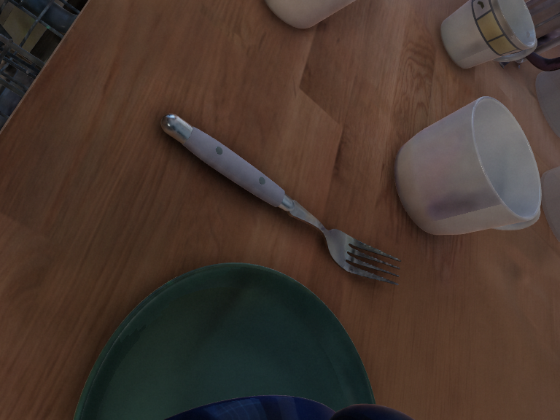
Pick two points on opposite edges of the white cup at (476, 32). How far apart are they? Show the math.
Real span: about 10.3 cm
Opposite edges: (441, 38), (533, 23)
Span in pixels = sqrt((533 - 441)^2 + (38 - 23)^2) = 93 px
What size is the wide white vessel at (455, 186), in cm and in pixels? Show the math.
Real span: about 12.4 cm
Opposite edges: (406, 211), (531, 148)
Span in pixels = sqrt((531 - 406)^2 + (211 - 148)^2) = 140 px
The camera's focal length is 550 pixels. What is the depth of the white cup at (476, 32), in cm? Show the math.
Depth = focal length * real span / span in pixels = 550 * 10.3 / 93 = 60.9 cm
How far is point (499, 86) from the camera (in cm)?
68.8
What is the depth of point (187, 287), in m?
0.28
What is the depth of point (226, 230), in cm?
33.3
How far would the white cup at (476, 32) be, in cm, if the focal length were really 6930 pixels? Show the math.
Depth = focal length * real span / span in pixels = 6930 * 10.3 / 93 = 767.5 cm
